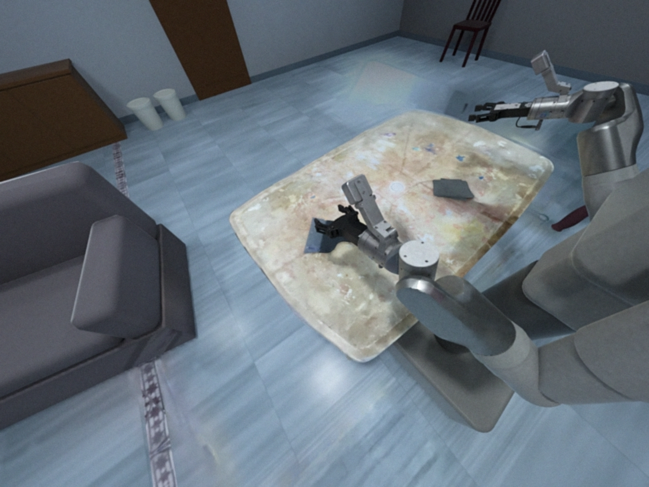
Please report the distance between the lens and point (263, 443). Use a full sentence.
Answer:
Point (263, 443) has a depth from the camera of 38.9 inches.
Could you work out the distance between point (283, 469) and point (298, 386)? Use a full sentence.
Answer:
Taking depth into account, point (283, 469) and point (298, 386) are 12.4 inches apart.
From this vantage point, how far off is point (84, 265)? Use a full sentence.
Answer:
Point (84, 265) sits 35.6 inches from the camera.
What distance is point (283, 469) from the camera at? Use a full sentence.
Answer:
From where the picture was taken, point (283, 469) is about 36.9 inches away.
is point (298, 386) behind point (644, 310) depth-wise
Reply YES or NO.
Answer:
YES
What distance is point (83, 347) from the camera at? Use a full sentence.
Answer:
The distance from the camera to point (83, 347) is 34.9 inches.
